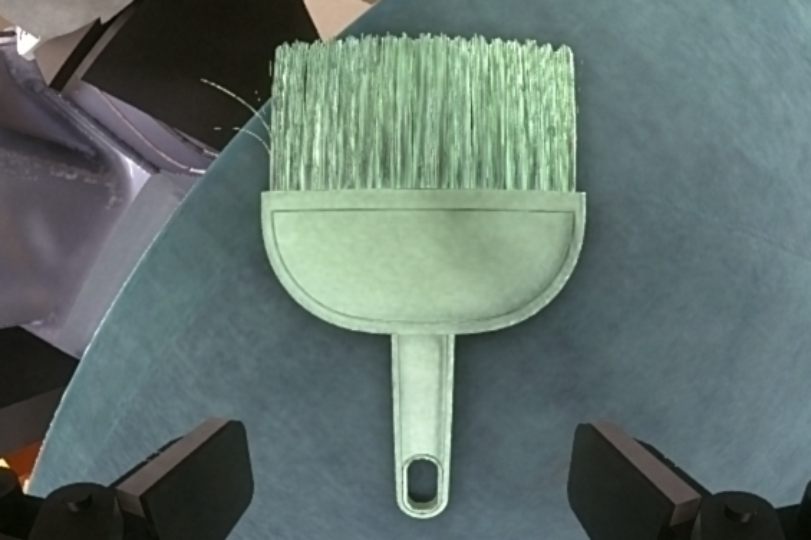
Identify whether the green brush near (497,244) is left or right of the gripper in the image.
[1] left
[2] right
[2] right
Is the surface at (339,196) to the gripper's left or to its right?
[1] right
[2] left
[2] left
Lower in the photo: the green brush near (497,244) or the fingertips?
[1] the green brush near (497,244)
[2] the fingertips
[2] the fingertips
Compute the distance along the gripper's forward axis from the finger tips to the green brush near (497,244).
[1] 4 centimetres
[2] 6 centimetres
[2] 6 centimetres
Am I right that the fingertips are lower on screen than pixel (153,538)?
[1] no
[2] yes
[1] no
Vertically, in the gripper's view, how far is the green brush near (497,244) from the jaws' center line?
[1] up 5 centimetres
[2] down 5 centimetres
[1] up 5 centimetres
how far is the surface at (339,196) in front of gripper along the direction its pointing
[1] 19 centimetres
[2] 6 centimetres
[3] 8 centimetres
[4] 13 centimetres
[2] 6 centimetres
